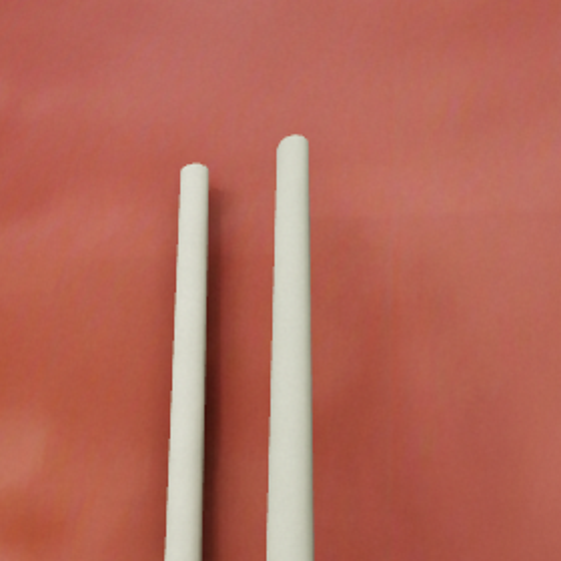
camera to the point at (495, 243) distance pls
233 millimeters
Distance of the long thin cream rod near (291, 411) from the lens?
161 millimeters
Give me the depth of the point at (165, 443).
215 millimeters
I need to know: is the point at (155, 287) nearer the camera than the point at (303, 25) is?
Yes
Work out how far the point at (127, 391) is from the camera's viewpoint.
226 millimeters
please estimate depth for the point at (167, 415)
220 millimeters
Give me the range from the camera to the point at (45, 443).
221 millimeters
